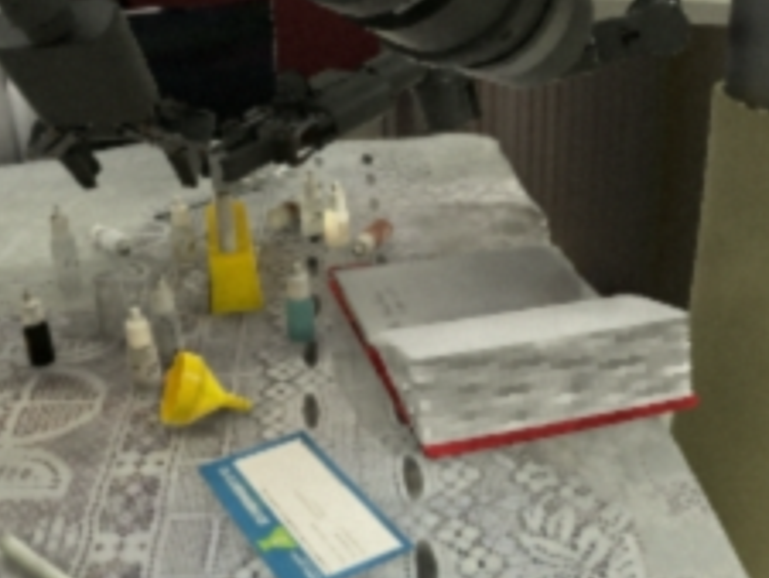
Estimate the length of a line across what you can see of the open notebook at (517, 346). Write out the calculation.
Actual size ≈ 24.1 cm
Opposite edges: (373, 363), (686, 327)
Size in pixels = sqrt((686 - 373)^2 + (363 - 327)^2) = 315 px
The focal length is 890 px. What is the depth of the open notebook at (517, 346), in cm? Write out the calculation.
Depth = focal length * actual size / size in pixels = 890 * 24.1 / 315 = 68.1 cm
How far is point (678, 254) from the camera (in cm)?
194.7
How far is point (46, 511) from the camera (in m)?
0.550
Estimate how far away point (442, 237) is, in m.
0.910
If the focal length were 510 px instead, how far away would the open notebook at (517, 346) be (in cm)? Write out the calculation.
Depth = focal length * actual size / size in pixels = 510 * 24.1 / 315 = 39.0 cm
